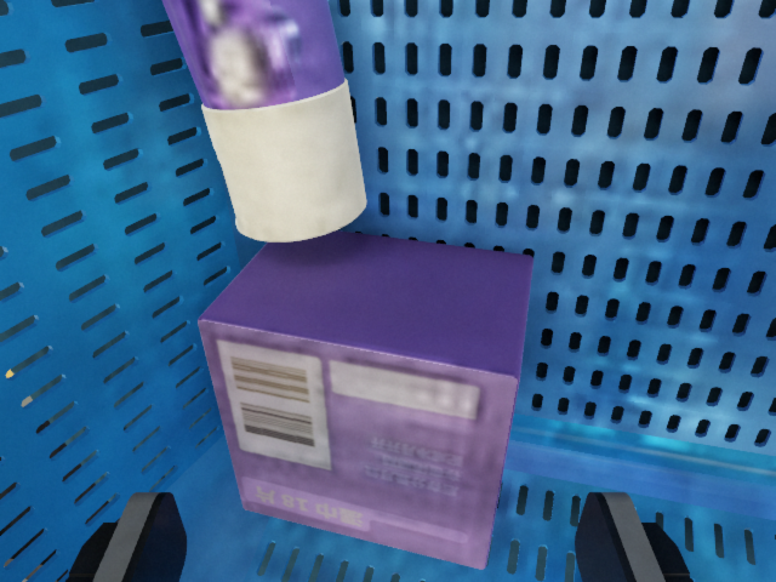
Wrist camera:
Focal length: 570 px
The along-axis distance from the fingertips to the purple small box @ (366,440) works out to 7 mm.
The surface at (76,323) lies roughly 74 mm from the fingertips.
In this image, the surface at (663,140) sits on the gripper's right.
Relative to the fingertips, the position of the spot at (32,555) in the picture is lower.
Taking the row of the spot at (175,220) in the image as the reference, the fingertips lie below it.
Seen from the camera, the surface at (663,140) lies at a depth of 122 mm.
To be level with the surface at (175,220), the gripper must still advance 42 mm.
